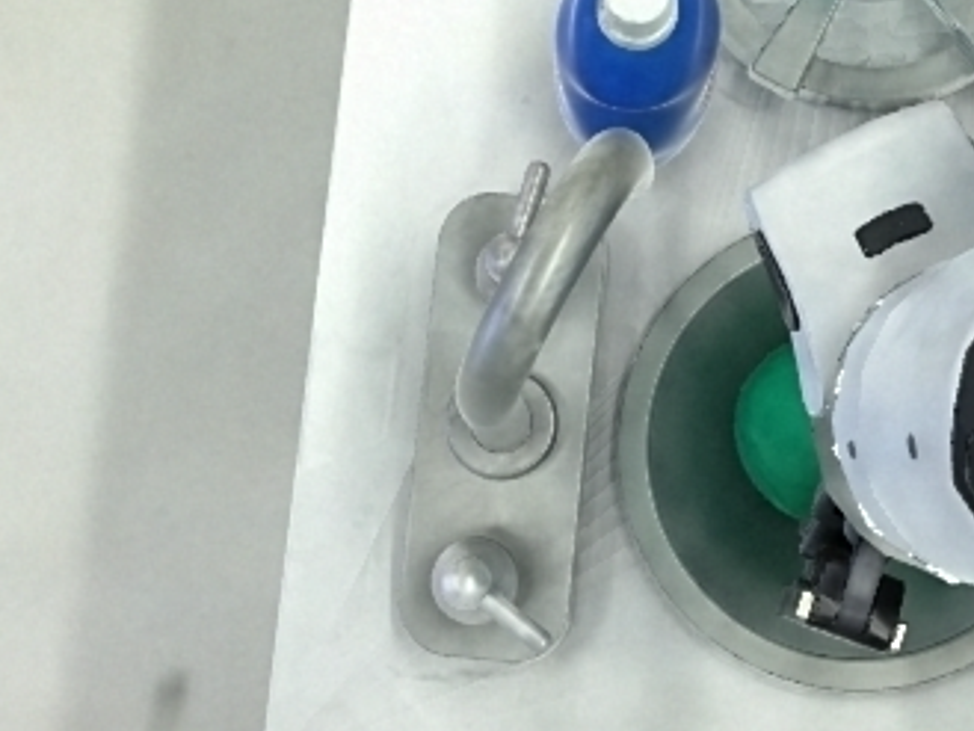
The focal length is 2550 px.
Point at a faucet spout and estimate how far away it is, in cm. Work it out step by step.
Pixel: (495, 350)
Opposite edges: (473, 436), (626, 127)
Size in the image = √((626 − 473)² + (436 − 127)²) = 345 px
Real size ≈ 10.4 cm
Depth = focal length × real size ÷ size in the image = 2550 × 10.4 ÷ 345 = 76.9 cm
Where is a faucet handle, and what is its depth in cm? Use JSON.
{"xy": [489, 584], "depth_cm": 80.5}
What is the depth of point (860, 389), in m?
0.658
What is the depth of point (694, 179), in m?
0.885
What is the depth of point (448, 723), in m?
0.860
